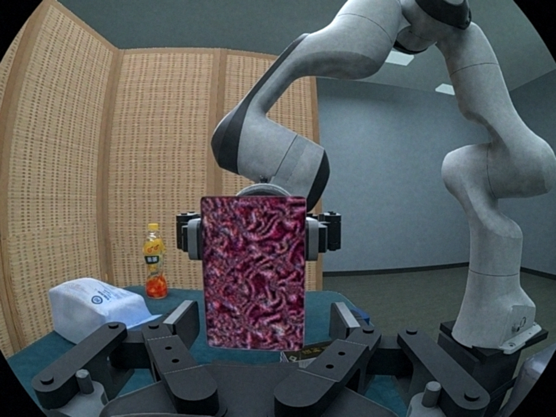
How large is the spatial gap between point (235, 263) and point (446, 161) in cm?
50.7

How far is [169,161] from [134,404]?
109.8 cm

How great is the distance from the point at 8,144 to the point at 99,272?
0.637 meters

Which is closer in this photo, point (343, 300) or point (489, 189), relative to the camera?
point (489, 189)

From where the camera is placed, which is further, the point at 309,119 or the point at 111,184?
the point at 309,119

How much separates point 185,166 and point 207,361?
2.717 feet

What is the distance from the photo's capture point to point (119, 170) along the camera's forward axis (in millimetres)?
989

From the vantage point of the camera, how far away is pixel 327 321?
23.32 inches

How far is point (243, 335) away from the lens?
0.462 ft

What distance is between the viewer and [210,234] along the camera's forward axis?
0.463 feet

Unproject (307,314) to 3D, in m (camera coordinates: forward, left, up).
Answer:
(0.641, -0.073, -0.265)

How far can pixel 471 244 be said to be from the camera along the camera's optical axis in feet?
1.383

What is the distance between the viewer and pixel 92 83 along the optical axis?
83.5 centimetres

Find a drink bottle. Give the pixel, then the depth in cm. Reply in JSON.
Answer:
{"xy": [156, 280], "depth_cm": 70.4}

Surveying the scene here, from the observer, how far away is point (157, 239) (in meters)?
0.710

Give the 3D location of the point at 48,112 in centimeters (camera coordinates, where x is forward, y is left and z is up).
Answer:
(63.8, 77.7, 32.4)

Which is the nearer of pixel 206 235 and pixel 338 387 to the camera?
pixel 338 387

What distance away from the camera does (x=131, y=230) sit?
1006 millimetres
